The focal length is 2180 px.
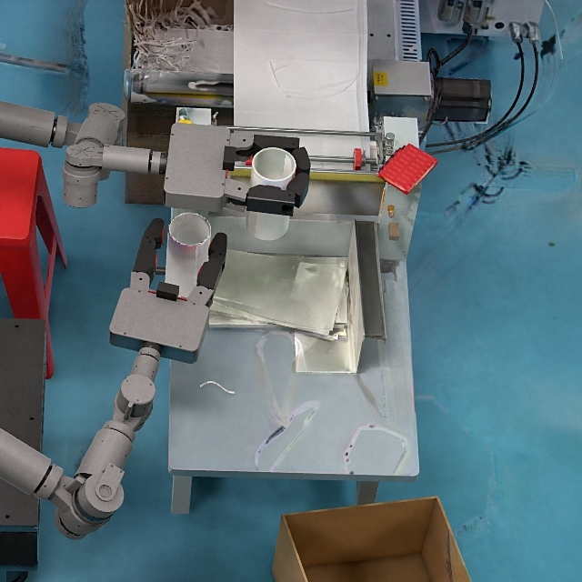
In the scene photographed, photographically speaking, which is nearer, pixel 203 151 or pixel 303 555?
pixel 203 151

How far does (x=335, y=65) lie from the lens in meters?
4.728

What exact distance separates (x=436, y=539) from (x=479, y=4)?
147.6 centimetres

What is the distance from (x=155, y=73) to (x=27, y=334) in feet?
2.324

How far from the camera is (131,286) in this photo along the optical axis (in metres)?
4.231

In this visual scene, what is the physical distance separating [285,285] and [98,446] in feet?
2.452

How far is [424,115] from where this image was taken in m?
4.984

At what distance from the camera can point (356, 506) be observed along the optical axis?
4.644 meters

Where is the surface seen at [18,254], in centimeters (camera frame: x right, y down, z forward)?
(-59.7, -8.1, 476.6)

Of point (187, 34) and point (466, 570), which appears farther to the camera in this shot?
point (187, 34)

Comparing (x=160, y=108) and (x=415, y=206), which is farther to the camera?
(x=160, y=108)

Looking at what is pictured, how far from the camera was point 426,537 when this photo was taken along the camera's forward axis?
188.85 inches

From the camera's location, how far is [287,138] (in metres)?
4.158

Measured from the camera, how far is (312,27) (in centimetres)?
477.8

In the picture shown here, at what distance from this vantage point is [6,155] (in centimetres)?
486.8

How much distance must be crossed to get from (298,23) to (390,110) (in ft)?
1.092

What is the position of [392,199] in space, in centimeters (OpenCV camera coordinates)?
(20.9, -18.8, 447.7)
